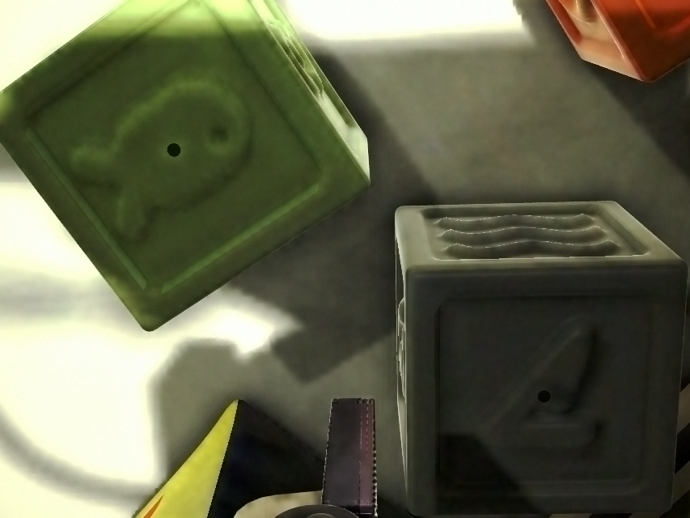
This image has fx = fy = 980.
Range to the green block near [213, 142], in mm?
About 183mm.
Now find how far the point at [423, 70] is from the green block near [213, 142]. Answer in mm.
About 69mm.
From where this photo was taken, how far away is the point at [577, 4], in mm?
About 194mm.
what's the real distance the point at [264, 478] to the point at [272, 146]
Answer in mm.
About 78mm.
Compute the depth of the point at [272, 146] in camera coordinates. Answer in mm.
About 184mm.
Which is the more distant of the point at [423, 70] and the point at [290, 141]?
The point at [423, 70].
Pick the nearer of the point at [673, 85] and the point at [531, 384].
The point at [531, 384].
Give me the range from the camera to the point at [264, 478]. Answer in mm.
About 219mm.
